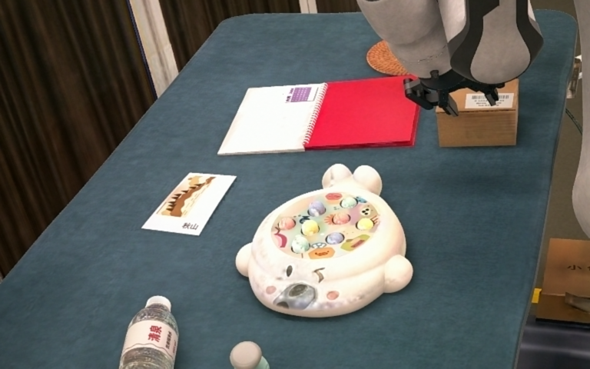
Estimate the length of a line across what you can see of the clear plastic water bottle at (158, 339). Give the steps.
Actual size ≈ 5.9 cm
Opposite edges: (126, 334), (177, 342)
Size in pixels = √((177 - 126)² + (342 - 334)²) = 52 px
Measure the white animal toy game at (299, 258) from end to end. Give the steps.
Actual size ≈ 20.6 cm
Opposite edges: (249, 282), (394, 214)
Size in pixels = √((394 - 249)² + (282 - 214)²) = 160 px
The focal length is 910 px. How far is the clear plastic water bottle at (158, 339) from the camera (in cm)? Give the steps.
Depth = focal length × actual size / size in pixels = 910 × 5.9 / 52 = 103.2 cm
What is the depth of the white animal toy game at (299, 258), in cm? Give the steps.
Depth = focal length × actual size / size in pixels = 910 × 20.6 / 160 = 117.2 cm
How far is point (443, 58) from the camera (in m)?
1.096
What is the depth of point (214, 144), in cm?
149.4
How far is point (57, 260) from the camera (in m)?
1.299
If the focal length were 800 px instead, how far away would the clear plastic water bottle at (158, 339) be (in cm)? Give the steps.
Depth = focal length × actual size / size in pixels = 800 × 5.9 / 52 = 90.8 cm
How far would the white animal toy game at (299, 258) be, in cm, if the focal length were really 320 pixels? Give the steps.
Depth = focal length × actual size / size in pixels = 320 × 20.6 / 160 = 41.2 cm
